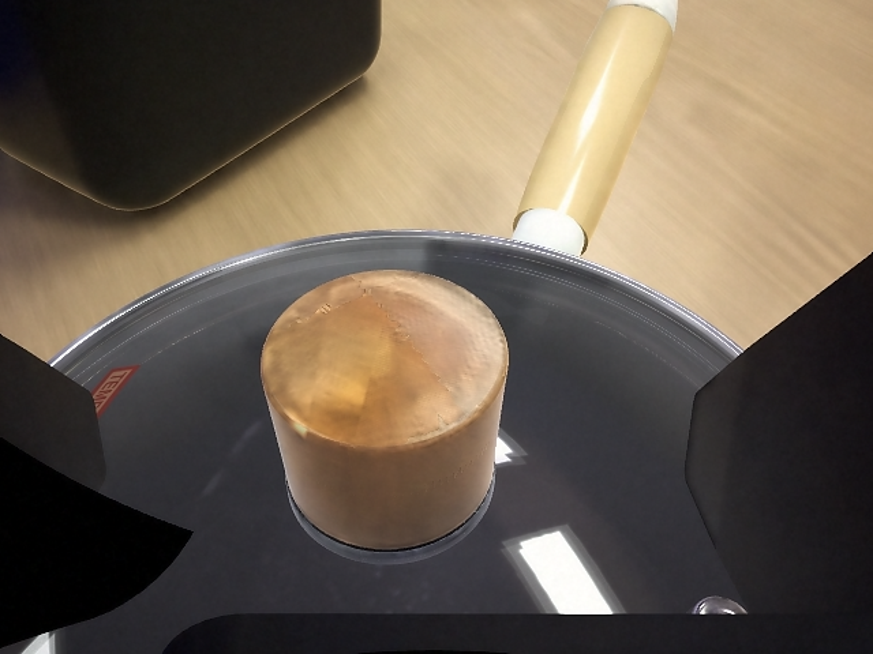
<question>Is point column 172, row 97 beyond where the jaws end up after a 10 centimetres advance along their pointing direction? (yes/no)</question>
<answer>yes</answer>
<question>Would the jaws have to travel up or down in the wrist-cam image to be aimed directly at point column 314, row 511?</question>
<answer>down</answer>
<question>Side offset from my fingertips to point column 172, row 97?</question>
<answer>left 9.1 centimetres</answer>
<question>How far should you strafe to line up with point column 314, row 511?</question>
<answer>left 1.4 centimetres</answer>
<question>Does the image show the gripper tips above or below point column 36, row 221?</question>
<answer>below</answer>
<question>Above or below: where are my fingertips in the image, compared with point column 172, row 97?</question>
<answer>below</answer>
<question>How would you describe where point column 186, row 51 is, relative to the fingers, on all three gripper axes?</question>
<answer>left 8.5 centimetres, up 1.0 centimetres and forward 24.8 centimetres</answer>
